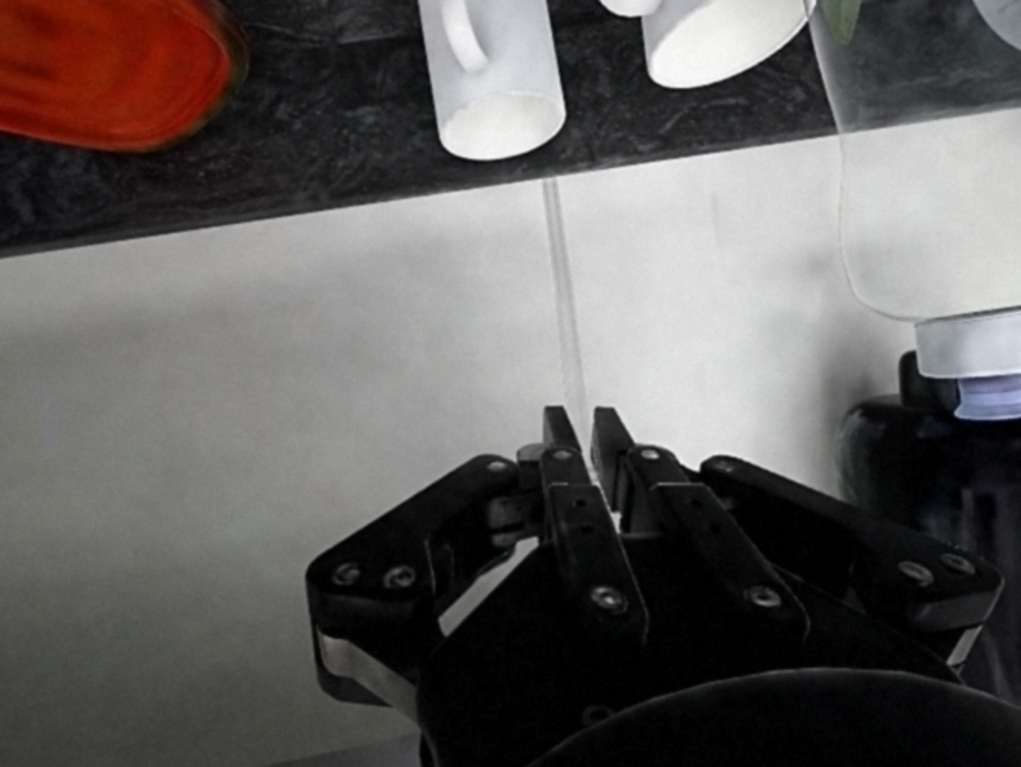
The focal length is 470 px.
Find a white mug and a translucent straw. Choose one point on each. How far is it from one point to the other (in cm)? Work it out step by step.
White mug: at (503, 17), depth ≈ 25.1 cm
Translucent straw: at (572, 349), depth ≈ 18.8 cm
Difference across the image ≈ 18.6 cm
Depth difference = 25.1 - 18.8 = 6.3 cm
Distance = √(difference across the image² + depth difference²) = √(18.6² + 6.3²) = 19.6 cm
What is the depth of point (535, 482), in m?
0.124
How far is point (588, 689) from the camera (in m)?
0.067
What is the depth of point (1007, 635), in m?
0.274
